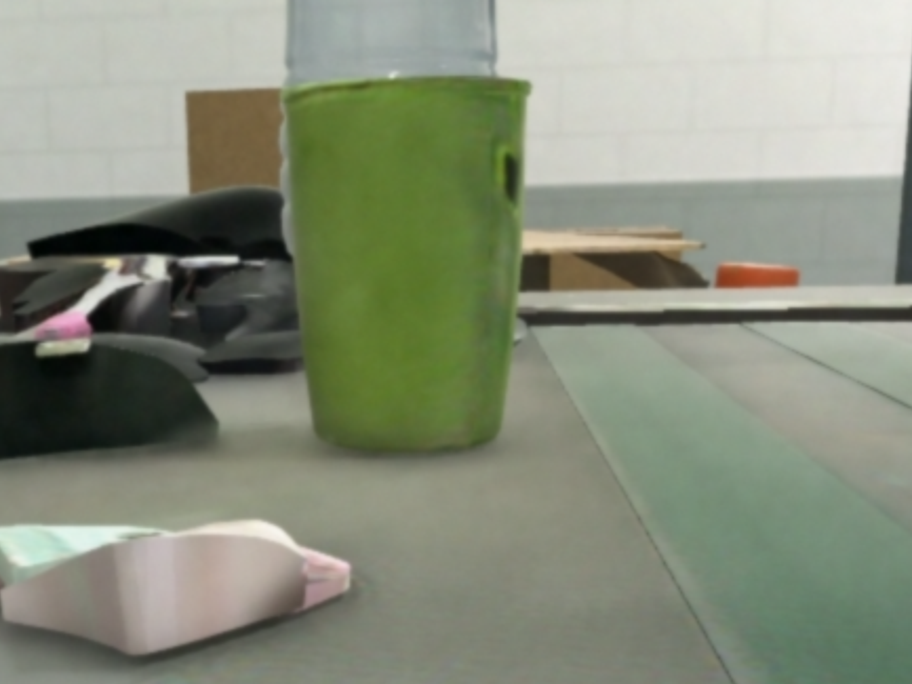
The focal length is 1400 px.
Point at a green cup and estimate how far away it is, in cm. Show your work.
Location: (363, 209)
Opposite edges: (406, 78), (406, 452)
Apparent size = 452 - 78 = 374 px
True size ~ 10.1 cm
Distance = focal length * true size / apparent size = 1400 * 10.1 / 374 = 37.8 cm
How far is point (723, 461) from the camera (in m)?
0.377
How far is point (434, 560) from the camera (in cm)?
28.9
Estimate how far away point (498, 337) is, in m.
0.397
